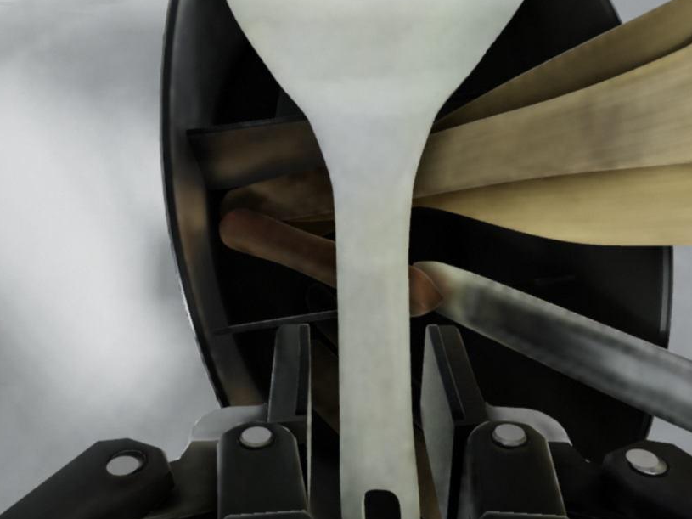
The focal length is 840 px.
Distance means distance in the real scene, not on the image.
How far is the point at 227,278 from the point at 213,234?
18 mm

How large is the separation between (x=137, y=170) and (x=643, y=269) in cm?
20.8

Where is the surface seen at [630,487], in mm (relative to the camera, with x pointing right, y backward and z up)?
(39, -115, -31)

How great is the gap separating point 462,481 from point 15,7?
0.288 m

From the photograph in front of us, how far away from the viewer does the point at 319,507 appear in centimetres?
24.8

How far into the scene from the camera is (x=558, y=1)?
22.3cm

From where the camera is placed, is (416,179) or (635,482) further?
(416,179)

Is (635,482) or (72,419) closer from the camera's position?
(635,482)

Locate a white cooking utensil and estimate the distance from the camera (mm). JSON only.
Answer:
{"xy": [424, 2], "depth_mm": 227}

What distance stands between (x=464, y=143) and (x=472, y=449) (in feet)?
0.384

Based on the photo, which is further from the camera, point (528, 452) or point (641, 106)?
point (641, 106)

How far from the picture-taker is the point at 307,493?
13.6 cm

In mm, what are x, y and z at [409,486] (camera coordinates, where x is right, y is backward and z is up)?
(17, -220, -59)

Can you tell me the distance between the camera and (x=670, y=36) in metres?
0.181

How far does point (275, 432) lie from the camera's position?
12.5cm

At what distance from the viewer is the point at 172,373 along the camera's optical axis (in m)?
0.334

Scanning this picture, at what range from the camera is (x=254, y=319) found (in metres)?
0.334

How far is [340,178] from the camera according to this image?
22.2cm
